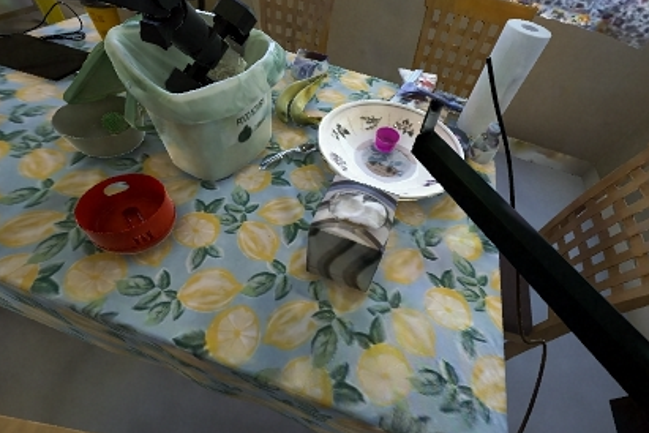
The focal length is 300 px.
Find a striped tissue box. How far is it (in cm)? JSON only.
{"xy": [360, 258], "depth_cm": 43.7}
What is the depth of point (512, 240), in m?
0.23
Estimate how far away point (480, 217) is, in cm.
24.7
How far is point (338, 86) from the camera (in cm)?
93.6
